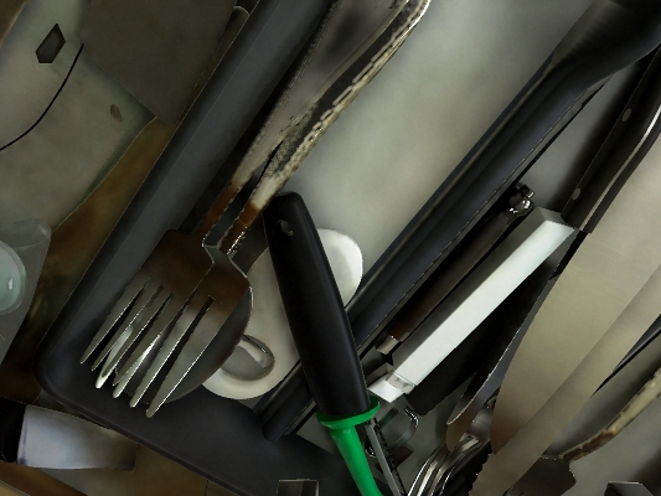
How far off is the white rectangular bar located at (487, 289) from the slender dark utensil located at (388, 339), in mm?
53
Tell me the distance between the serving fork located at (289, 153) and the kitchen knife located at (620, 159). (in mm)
133
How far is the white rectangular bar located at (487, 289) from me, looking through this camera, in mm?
337
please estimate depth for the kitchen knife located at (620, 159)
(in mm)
305
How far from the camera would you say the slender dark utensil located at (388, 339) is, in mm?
356
